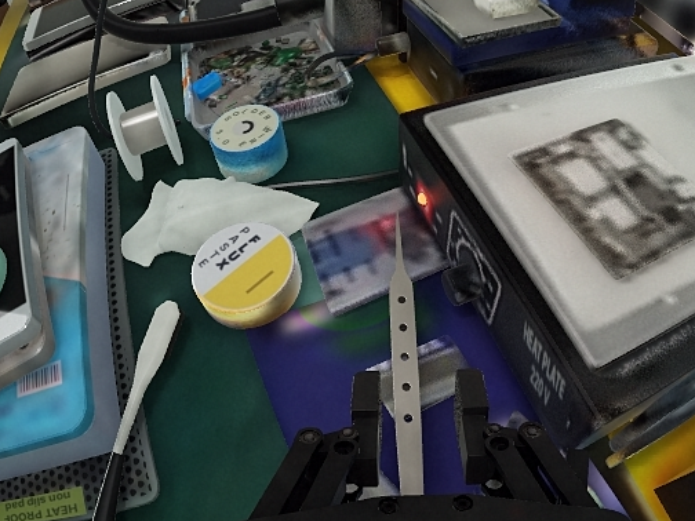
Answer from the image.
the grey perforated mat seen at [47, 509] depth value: 18.4 centimeters
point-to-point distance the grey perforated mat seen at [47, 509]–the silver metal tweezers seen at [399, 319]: 17.6 centimeters
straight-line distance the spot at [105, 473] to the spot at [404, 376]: 13.3 centimeters
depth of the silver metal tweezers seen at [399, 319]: 21.0 centimeters
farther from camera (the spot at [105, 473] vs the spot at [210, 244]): the spot at [210, 244]
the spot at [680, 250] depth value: 16.9 centimeters
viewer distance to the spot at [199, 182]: 27.3 centimeters
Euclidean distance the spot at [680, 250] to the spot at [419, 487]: 13.2 centimeters
